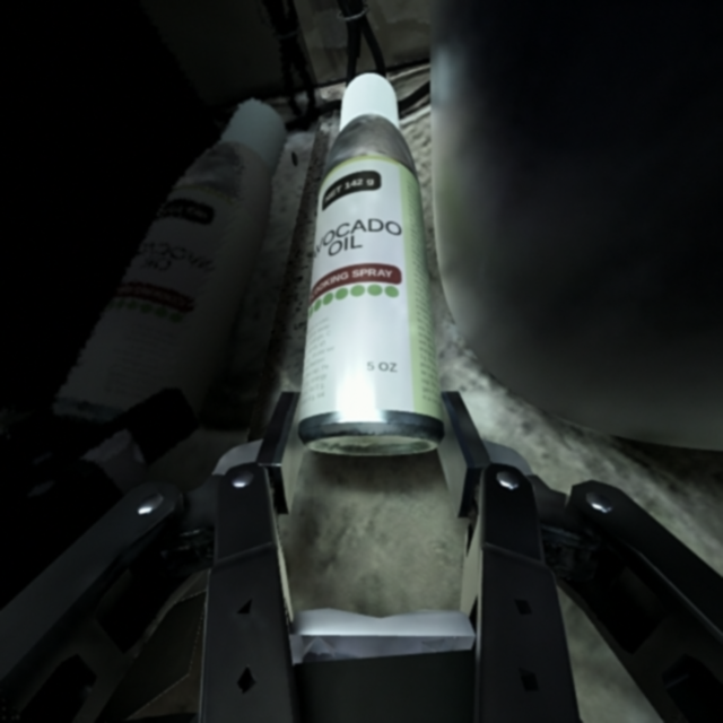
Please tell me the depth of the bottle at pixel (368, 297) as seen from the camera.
106 mm

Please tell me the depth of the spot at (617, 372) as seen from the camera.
79 mm

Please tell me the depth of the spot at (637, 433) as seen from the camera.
108 mm

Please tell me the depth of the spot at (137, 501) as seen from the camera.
70 mm

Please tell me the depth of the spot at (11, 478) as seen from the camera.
60 mm

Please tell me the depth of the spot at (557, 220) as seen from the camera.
60 mm

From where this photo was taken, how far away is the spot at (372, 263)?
111 mm

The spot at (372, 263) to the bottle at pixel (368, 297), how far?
15 mm

